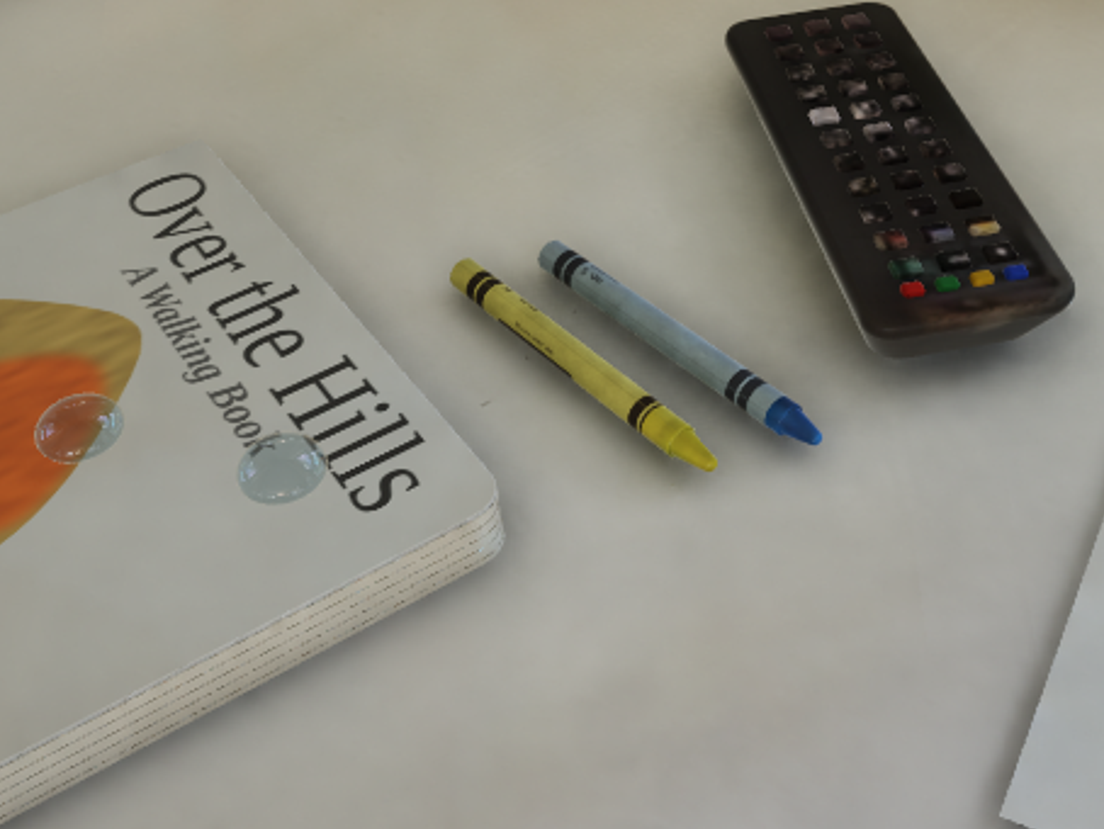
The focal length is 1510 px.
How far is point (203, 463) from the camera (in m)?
0.311
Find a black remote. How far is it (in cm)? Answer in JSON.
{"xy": [988, 268], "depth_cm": 33.8}
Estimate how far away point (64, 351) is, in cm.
33.9
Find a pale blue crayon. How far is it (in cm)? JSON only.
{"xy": [648, 326], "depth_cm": 34.8}
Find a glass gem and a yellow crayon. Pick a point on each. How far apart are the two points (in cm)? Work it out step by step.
Glass gem: at (297, 458), depth ≈ 29.9 cm
Yellow crayon: at (667, 438), depth ≈ 32.1 cm
Offset across the image ≈ 7.4 cm
Depth offset = 32.1 − 29.9 = 2.2 cm
Straight-line distance = √(offset across the image² + depth offset²) = √(7.4² + 2.2²) = 7.7 cm
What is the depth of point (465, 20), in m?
0.469
